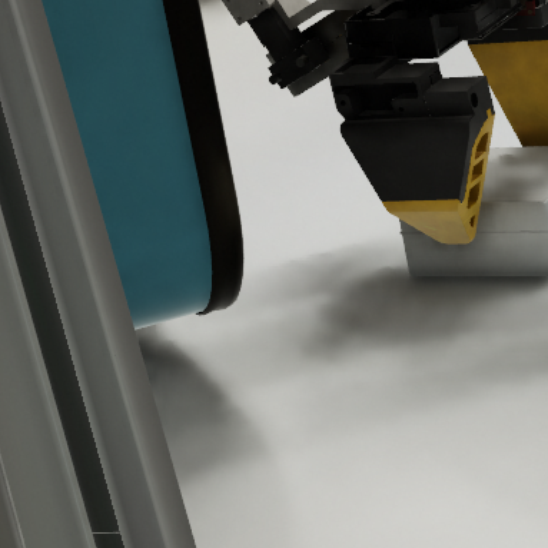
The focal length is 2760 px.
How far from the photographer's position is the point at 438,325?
1.134m

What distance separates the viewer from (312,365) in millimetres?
1119

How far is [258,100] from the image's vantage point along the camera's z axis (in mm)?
1521

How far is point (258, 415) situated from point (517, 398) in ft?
0.343

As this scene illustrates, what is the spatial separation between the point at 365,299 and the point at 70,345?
0.494 meters

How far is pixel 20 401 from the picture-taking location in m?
0.694

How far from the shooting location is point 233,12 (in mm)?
1194

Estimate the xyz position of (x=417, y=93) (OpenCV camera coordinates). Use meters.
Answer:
(0.058, -0.073, 1.124)

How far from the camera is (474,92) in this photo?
1111 millimetres

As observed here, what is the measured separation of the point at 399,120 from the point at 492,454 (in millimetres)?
181

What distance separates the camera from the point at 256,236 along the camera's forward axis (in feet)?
4.241

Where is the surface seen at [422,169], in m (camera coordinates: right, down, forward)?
(0.061, -0.043, 1.124)

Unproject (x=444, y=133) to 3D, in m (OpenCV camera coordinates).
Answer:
(0.069, -0.056, 1.112)

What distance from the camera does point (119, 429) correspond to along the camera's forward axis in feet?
2.308

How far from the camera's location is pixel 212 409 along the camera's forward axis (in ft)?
3.591
